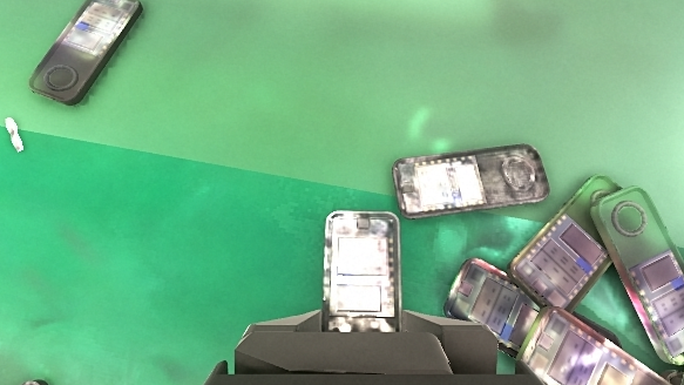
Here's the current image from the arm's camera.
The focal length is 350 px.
The estimated depth of pixel (669, 188) from the camera is 26 cm.
Pixel (284, 63) has a depth from the camera of 30 cm.
Depth comparison of pixel (371, 284) and pixel (395, 175): the farther is pixel (395, 175).
The distance between the lens and pixel (87, 99) is 30 cm.
